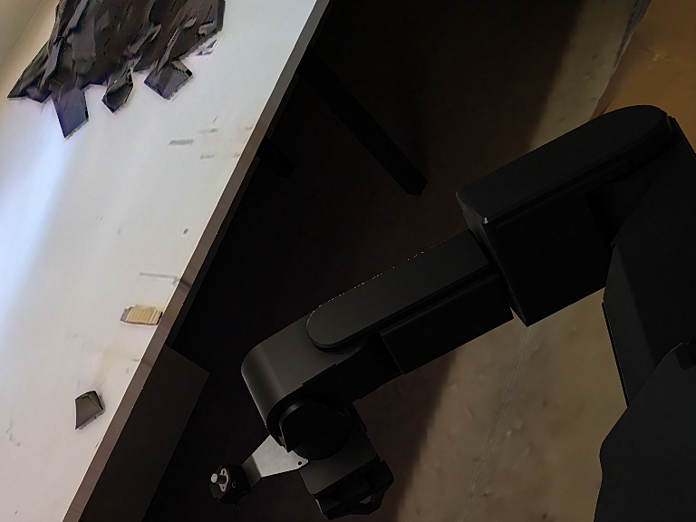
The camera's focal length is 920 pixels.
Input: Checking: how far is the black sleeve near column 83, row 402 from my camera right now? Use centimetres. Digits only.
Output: 118.6
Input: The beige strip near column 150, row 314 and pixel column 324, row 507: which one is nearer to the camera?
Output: pixel column 324, row 507
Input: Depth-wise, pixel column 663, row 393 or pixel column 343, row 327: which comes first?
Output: pixel column 663, row 393
